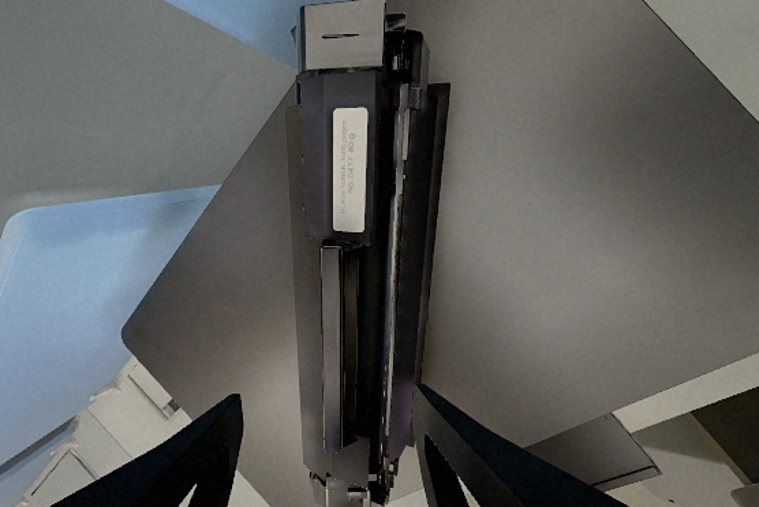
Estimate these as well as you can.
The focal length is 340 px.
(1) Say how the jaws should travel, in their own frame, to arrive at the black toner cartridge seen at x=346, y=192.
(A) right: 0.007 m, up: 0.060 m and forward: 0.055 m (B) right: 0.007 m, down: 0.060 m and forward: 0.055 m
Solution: (A)
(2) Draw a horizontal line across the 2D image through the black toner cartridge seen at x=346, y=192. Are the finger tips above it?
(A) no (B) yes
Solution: (A)
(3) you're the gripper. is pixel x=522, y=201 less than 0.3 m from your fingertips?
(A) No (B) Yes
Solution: (B)
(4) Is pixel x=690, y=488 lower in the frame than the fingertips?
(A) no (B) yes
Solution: (B)
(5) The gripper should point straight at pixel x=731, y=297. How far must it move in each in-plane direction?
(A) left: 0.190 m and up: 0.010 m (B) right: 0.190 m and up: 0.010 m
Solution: (B)
